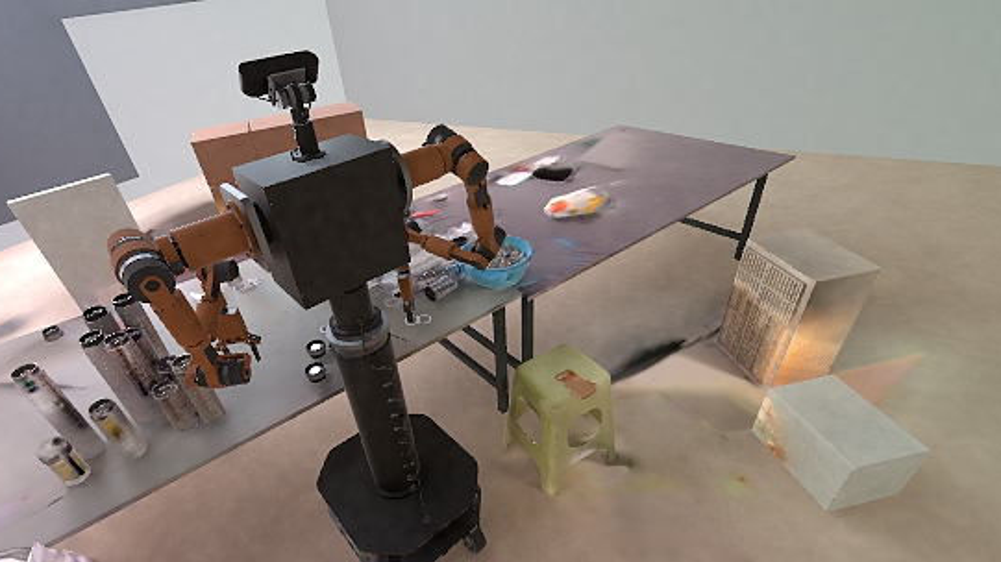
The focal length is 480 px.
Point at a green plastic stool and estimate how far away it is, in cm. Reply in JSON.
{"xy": [544, 390], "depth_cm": 175.6}
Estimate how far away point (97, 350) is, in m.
1.34
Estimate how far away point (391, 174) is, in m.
1.00
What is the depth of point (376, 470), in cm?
149.1
